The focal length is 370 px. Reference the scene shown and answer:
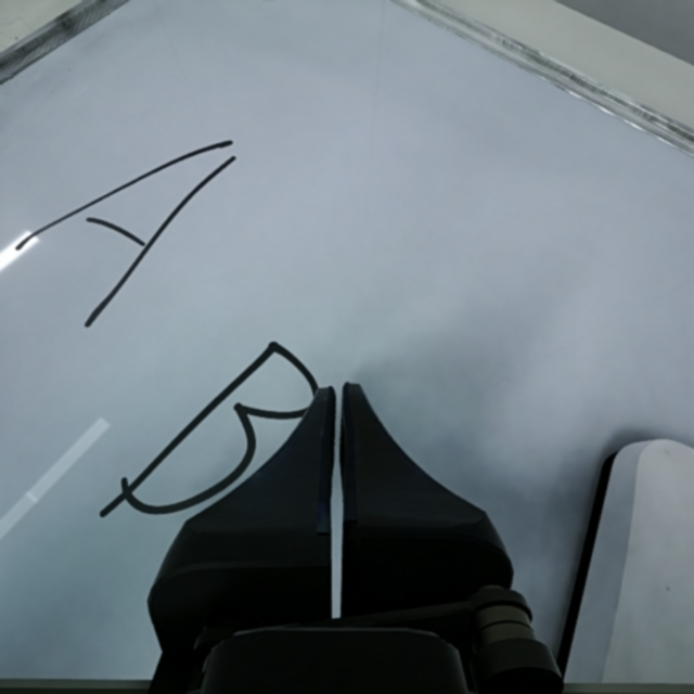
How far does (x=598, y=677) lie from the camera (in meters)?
0.109

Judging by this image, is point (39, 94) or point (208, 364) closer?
point (208, 364)

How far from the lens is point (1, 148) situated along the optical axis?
0.199 metres

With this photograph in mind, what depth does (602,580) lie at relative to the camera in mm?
123

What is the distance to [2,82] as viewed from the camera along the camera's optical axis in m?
0.214

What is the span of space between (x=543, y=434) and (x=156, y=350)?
6.67 inches

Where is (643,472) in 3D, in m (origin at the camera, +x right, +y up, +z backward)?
(0.101, -0.043, -0.128)

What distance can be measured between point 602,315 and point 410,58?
0.186 m

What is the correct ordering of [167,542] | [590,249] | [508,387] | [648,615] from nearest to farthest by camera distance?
1. [648,615]
2. [167,542]
3. [508,387]
4. [590,249]

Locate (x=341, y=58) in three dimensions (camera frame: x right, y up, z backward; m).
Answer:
(-0.004, 0.173, -0.225)

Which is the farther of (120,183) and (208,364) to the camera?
(120,183)

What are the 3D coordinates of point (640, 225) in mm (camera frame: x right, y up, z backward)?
(148, 62, -190)

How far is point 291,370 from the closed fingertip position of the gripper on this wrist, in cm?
4.7

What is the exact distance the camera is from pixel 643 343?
0.556 ft

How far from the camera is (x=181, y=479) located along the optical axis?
0.148m

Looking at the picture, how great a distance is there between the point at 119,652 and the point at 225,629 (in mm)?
126

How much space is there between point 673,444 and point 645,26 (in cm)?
30.3

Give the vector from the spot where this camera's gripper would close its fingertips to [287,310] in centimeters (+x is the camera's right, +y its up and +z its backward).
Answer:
(-2.5, 3.7, -4.9)

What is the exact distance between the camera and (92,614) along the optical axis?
0.438ft

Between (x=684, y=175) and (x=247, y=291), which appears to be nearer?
(x=247, y=291)

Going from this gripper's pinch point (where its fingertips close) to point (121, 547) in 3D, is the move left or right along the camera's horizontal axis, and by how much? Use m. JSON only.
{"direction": "left", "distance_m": 0.082}

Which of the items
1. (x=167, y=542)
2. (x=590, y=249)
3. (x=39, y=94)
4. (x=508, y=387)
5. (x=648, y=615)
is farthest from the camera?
(x=39, y=94)

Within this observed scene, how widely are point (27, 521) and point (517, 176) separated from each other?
0.269 m

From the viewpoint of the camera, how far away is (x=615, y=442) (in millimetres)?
155

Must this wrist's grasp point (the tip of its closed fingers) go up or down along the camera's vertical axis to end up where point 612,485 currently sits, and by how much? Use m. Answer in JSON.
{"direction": "down", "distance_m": 0.030}

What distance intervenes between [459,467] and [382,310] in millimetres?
75

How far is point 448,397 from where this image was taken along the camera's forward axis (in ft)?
0.526
